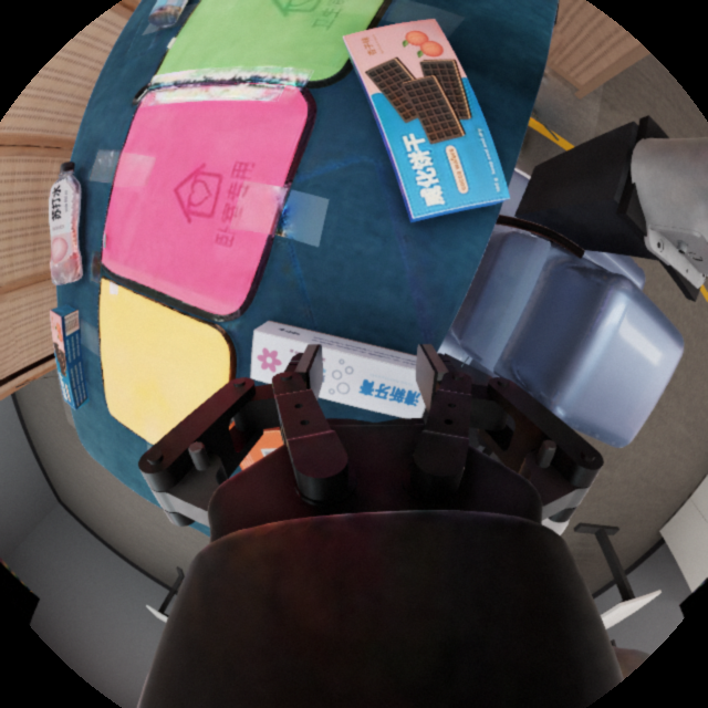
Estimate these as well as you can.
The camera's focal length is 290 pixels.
Depth estimate for the pink mat at x=187, y=188, please.
a) 108.5 cm
b) 13.8 cm
c) 54.5 cm
d) 27.4 cm
-> d
Give the depth of the spot at pixel x=180, y=179 relative to the camera.
a) 12.3 cm
b) 27.0 cm
c) 40.0 cm
d) 18.2 cm
-> b
What's the distance to the clear drink bottle at x=69, y=190 from the camera position?
a) 15.4 cm
b) 25.0 cm
c) 40.7 cm
-> b
Can you tell if the spot at pixel x=318, y=221 is more than 17 cm away from the camera?
a) No
b) Yes
-> b
how far the spot at pixel x=383, y=346 from the spot at pixel x=180, y=179
a) 21.1 cm
b) 32.4 cm
-> b
I'd like the distance from the camera to the spot at pixel x=383, y=346.
a) 31.6 cm
b) 17.5 cm
c) 103.7 cm
d) 57.3 cm
-> a
What's the camera's distance to the spot at pixel x=320, y=320?
a) 20.1 cm
b) 31.6 cm
c) 49.5 cm
d) 12.8 cm
-> b
